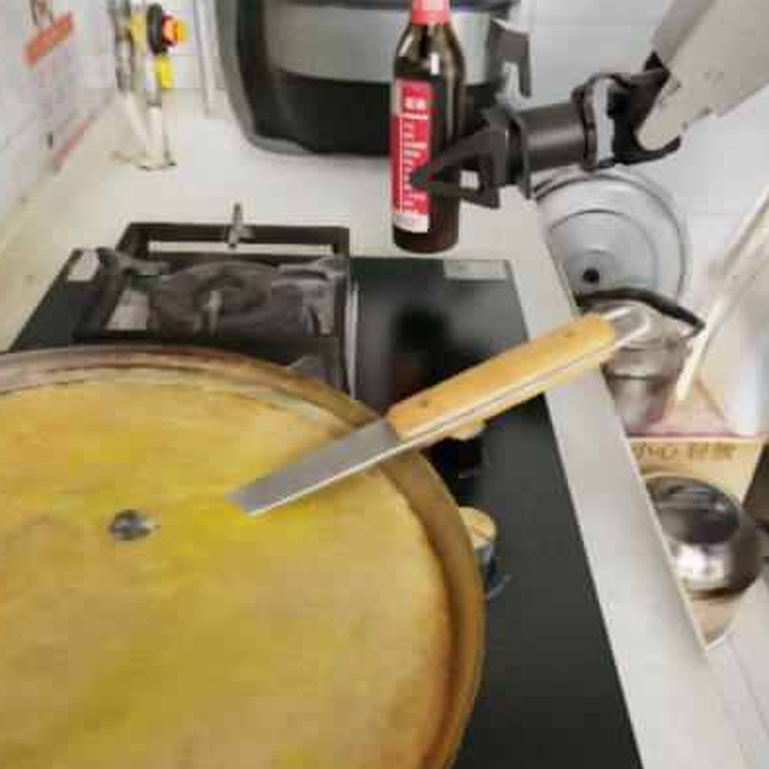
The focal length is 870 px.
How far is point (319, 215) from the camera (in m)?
0.998
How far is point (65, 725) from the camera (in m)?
0.277
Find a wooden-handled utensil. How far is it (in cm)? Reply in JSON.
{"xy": [531, 375], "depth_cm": 36.9}
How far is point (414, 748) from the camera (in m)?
0.273
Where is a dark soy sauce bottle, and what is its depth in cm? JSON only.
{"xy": [434, 217], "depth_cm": 78.2}
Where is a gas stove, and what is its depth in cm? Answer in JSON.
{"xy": [280, 344], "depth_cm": 64.9}
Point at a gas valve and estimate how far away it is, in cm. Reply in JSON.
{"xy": [172, 30], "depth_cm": 103.9}
